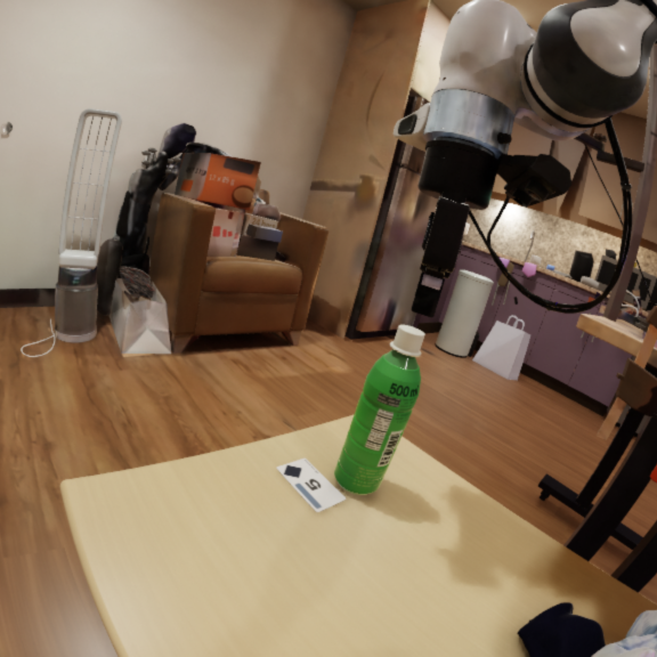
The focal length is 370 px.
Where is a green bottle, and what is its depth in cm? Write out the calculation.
Position in the image: (380, 435)
Edges: (353, 414), (403, 432)
Size in the image = √((403 - 353)² + (432 - 414)²) = 53 px
Actual size ≈ 6.0 cm
Depth = focal length × actual size / size in the image = 370 × 6.0 / 53 = 41.9 cm
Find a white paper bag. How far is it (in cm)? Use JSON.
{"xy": [152, 324], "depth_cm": 152.4}
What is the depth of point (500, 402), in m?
1.99
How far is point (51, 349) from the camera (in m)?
1.31
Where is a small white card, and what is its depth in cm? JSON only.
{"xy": [310, 485], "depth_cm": 42.0}
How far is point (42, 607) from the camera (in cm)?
43.0
